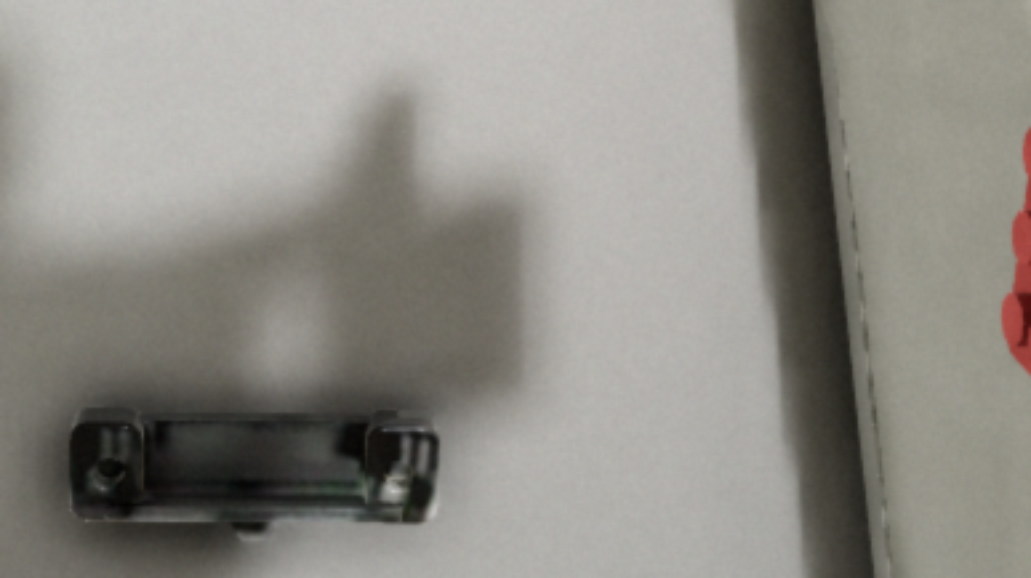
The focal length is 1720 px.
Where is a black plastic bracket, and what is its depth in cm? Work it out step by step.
Location: (225, 483)
Endpoints: (69, 473), (439, 476)
Size in pixels = √((439 − 69)² + (476 − 473)²) = 370 px
Real size ≈ 6.0 cm
Depth = focal length × real size ÷ size in pixels = 1720 × 6.0 ÷ 370 = 27.9 cm
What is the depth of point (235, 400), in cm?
28.8
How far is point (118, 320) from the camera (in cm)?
28.5
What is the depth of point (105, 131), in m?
0.280
